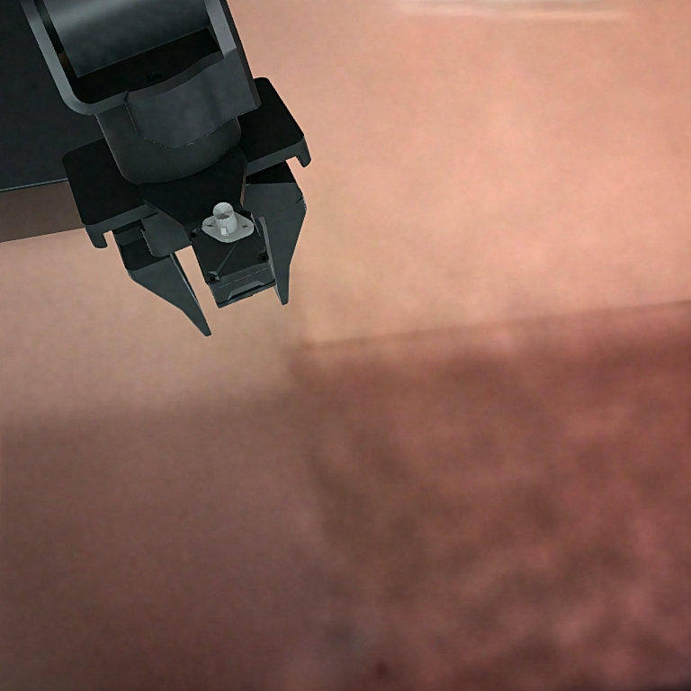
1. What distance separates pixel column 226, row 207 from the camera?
~45.4 cm
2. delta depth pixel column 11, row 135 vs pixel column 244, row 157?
~71.4 cm
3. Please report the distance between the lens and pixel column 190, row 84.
~48.6 cm
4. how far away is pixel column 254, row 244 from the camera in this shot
~46.2 cm
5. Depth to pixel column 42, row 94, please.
~123.9 cm
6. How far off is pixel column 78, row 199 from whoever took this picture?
~52.8 cm
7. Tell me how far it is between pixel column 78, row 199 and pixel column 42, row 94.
~76.1 cm
